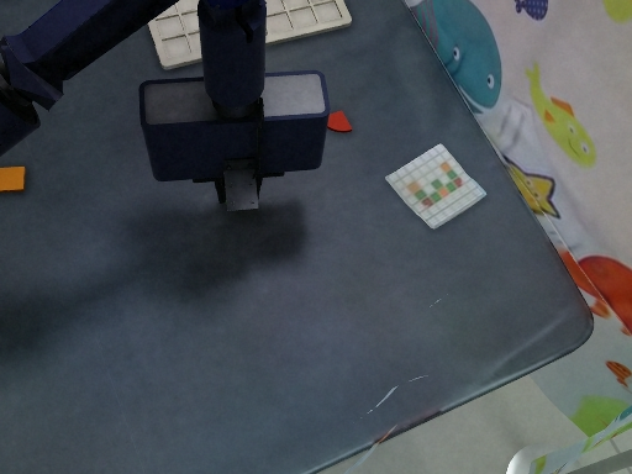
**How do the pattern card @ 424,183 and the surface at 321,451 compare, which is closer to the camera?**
surface at 321,451

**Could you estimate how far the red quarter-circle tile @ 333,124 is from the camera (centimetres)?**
80.4

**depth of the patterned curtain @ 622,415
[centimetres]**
70.6

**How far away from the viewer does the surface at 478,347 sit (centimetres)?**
71.4

